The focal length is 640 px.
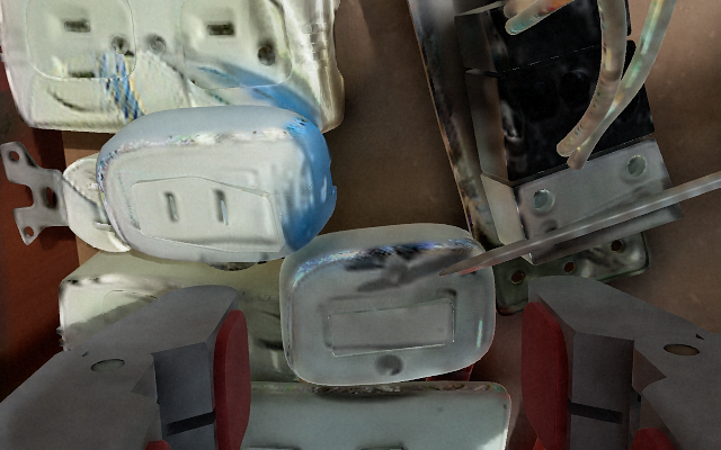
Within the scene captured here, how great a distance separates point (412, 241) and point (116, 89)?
0.300 feet

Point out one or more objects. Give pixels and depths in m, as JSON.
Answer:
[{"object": "white small switch", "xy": [359, 311], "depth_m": 0.168}]

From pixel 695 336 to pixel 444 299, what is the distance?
6.0cm

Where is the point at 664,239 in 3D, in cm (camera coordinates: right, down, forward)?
(9.3, 0.4, 19.6)

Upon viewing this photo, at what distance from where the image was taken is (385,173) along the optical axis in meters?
0.20

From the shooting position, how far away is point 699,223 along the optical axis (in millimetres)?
193

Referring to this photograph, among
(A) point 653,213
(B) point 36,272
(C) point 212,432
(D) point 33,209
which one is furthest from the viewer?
(B) point 36,272

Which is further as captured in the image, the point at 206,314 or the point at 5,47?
the point at 5,47

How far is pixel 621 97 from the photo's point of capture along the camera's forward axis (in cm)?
10.5

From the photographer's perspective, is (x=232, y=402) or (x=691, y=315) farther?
(x=691, y=315)

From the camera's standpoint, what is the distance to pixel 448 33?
169mm

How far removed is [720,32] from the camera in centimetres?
17.6

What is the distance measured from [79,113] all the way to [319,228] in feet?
0.25

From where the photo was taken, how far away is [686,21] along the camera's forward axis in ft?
0.58

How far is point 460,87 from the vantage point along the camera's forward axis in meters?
0.17

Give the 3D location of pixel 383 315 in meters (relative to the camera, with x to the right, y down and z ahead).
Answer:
(0.006, 0.023, 0.167)

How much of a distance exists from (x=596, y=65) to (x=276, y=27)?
0.257 ft

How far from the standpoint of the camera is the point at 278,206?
161mm
